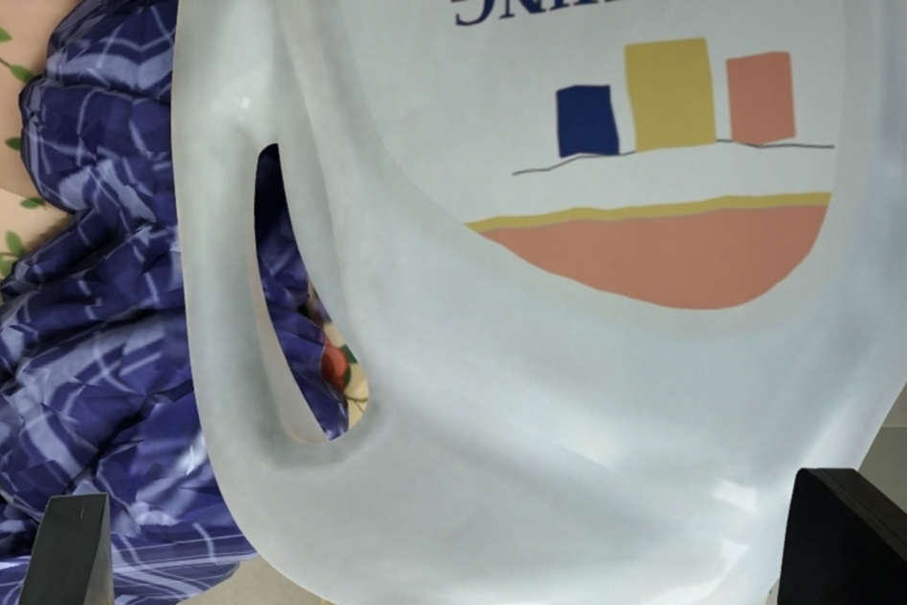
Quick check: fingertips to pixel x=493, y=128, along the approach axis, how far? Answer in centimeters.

About 11.6cm, forward only.

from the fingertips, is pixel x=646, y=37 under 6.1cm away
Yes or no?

no

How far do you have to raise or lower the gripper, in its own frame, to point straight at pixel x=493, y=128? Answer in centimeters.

Move the gripper 3.1cm up.

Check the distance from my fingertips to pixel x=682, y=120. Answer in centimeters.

Close to 13.0cm.

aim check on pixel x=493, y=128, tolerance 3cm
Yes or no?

no

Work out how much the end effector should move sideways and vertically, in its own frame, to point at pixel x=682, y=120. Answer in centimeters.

Go 7.0cm right and 3.4cm up.

